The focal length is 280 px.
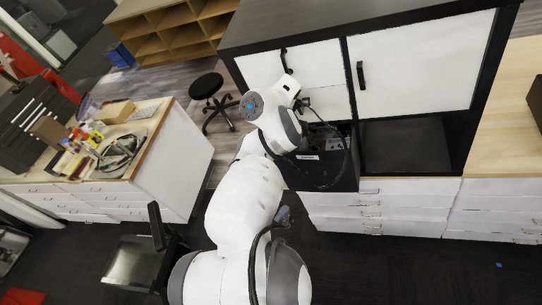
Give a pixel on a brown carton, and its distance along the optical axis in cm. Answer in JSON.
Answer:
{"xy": [124, 106], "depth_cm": 228.1}

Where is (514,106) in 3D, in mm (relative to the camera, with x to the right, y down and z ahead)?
(1096, -205, 1254)

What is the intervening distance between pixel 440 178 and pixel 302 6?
0.93m

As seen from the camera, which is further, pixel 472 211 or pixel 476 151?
pixel 472 211

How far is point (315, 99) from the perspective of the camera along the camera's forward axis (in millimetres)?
960

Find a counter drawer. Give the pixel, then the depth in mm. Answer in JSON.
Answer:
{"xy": [413, 200], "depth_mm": 1397}

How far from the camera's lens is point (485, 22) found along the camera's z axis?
2.148 ft

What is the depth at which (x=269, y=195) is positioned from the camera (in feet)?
1.45

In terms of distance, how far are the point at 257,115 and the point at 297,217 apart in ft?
5.62

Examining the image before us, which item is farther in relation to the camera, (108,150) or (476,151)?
(108,150)

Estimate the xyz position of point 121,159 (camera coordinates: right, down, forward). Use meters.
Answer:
(-1.079, 0.053, 2.003)

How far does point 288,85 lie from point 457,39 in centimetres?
43.5

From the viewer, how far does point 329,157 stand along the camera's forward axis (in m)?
1.01

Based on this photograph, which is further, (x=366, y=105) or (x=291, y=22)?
(x=366, y=105)

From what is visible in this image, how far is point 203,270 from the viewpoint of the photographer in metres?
0.40

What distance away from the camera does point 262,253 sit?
38.6 centimetres

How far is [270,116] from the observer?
25.68 inches

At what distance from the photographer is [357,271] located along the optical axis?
1849 millimetres

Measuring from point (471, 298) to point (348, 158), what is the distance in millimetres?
1300
